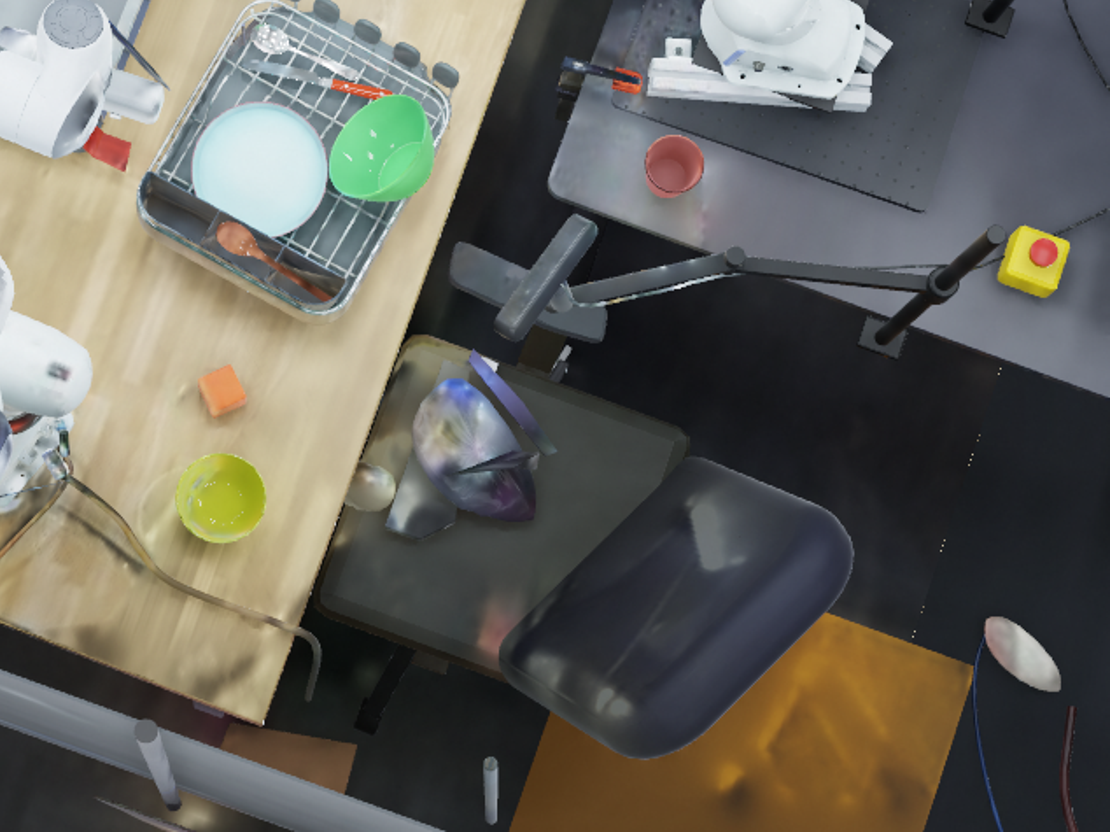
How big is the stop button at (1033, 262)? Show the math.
Physical size ~ 8.3 cm
Edge pixels: (1024, 290), (1043, 232)
Size in the image = sqrt((1043 - 1024)**2 + (290 - 232)**2) = 61 px
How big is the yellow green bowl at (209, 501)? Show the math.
Physical size ~ 12.0 cm
Edge pixels: (175, 498), (265, 498)
Size in the image = 265 - 175 = 90 px
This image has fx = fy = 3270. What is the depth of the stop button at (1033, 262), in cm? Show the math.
Depth = focal length * physical size / size in the image = 3270 * 8.3 / 61 = 444.9 cm
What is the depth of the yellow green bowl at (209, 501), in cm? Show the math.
Depth = focal length * physical size / size in the image = 3270 * 12.0 / 90 = 436.0 cm
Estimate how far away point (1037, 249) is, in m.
4.380
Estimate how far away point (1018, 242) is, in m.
4.417
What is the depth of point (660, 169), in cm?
446.2
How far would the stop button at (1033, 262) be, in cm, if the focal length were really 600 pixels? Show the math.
Depth = focal length * physical size / size in the image = 600 * 8.3 / 61 = 81.6 cm
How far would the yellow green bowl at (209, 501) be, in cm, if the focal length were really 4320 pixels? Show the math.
Depth = focal length * physical size / size in the image = 4320 * 12.0 / 90 = 576.0 cm
